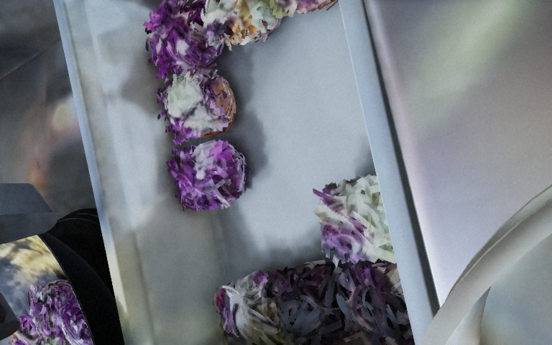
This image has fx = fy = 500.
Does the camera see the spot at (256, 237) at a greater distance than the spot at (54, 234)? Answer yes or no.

No

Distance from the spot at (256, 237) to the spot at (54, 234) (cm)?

Roughly 32.1cm in a straight line.

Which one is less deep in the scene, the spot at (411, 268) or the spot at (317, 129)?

The spot at (411, 268), I think.

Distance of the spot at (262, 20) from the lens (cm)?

41.1cm, roughly.

